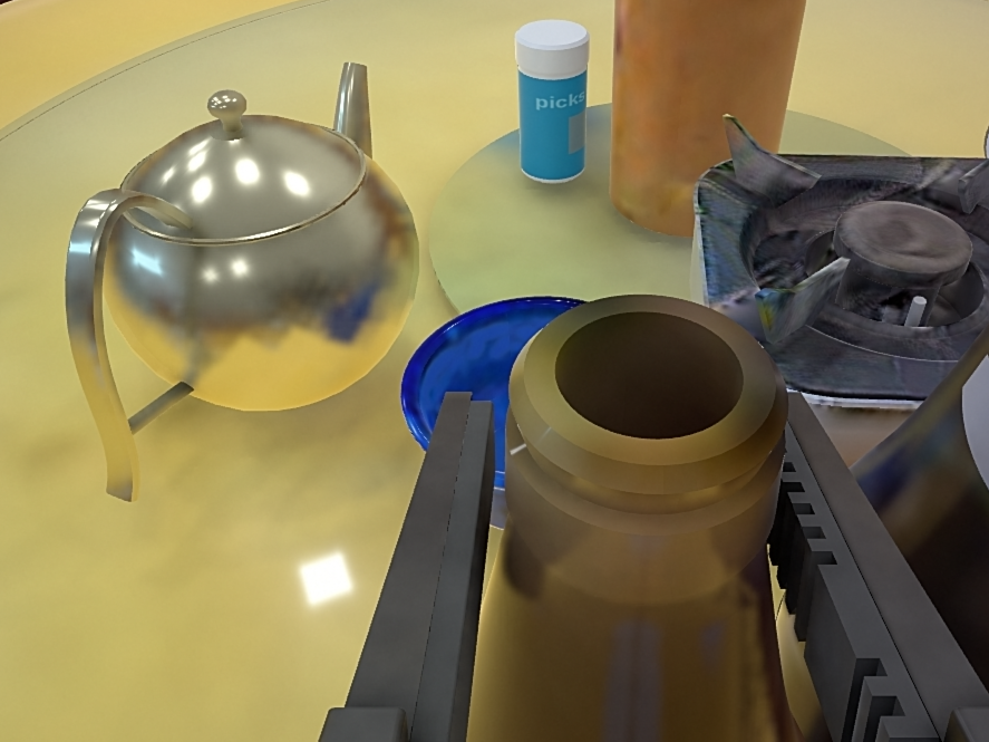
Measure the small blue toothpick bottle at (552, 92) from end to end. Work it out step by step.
Actual size: about 9.6 cm
Endpoints: (552, 20), (552, 182)
Size in pixels = 182 - 20 = 162 px
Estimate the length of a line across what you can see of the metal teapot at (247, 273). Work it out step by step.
Actual size: about 13.6 cm
Endpoints: (68, 330), (413, 222)
Size in pixels = sqrt((413 - 68)^2 + (330 - 222)^2) = 362 px
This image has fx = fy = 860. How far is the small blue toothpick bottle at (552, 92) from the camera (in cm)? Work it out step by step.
Distance = focal length * actual size / size in pixels = 860 * 9.6 / 162 = 51.0 cm
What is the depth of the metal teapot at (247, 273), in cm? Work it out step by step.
Distance = focal length * actual size / size in pixels = 860 * 13.6 / 362 = 32.3 cm
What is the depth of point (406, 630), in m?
0.077
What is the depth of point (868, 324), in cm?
33.1
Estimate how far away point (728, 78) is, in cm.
43.2
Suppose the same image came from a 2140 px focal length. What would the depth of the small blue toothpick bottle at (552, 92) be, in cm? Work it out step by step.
Distance = focal length * actual size / size in pixels = 2140 * 9.6 / 162 = 126.8 cm
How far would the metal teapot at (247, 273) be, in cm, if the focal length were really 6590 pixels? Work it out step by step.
Distance = focal length * actual size / size in pixels = 6590 * 13.6 / 362 = 247.6 cm
